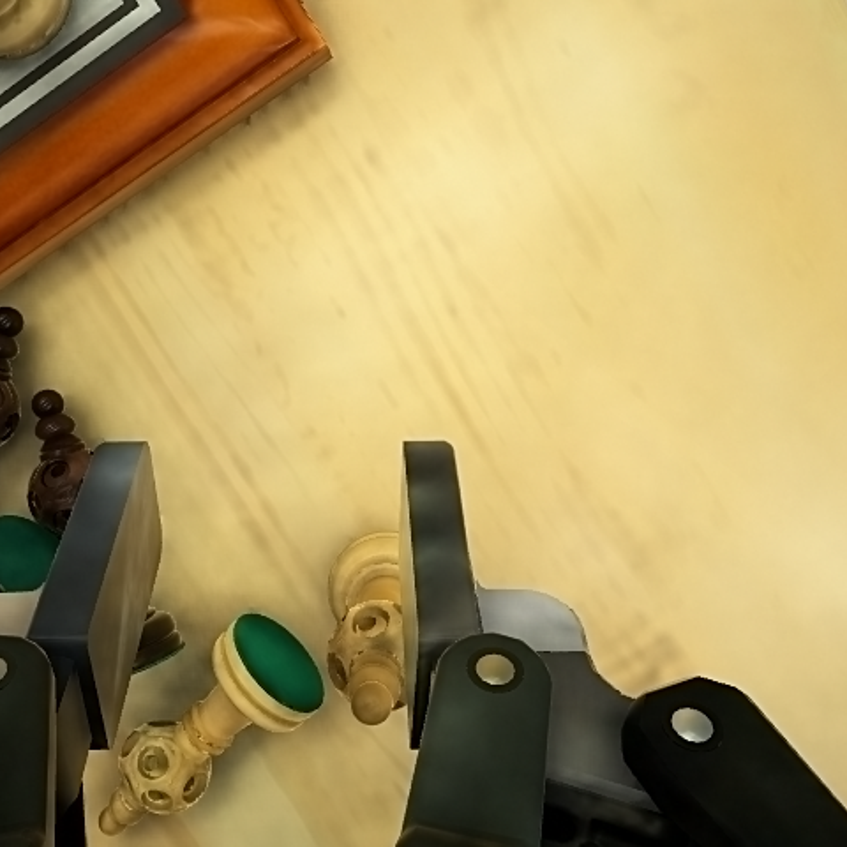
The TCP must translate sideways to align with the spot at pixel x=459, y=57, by 4 centimetres right.
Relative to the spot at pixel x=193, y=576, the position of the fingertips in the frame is higher.
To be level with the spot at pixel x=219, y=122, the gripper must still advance 10 centimetres.
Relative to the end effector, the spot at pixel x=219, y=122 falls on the left.
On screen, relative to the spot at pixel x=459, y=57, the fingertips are lower.
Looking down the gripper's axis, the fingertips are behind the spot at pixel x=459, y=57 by 11 centimetres.
